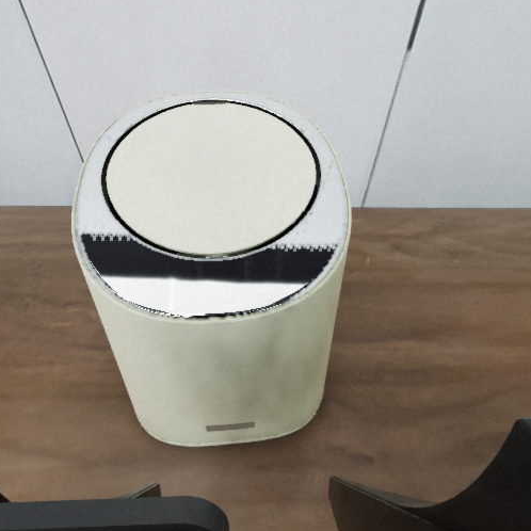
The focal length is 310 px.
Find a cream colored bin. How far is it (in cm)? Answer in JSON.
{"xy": [266, 351], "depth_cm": 13.2}
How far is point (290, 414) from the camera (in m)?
0.180
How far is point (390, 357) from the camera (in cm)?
23.8
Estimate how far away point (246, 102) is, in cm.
17.7
